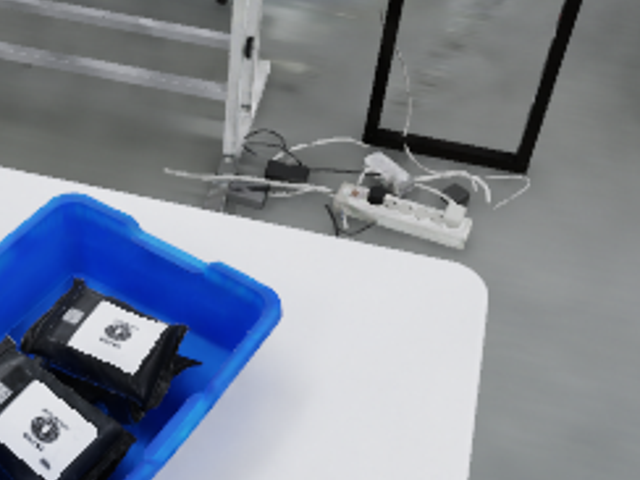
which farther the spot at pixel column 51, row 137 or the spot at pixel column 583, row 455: The spot at pixel column 51, row 137
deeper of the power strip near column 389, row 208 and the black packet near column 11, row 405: The power strip
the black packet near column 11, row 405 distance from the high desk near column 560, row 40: 1.6 meters
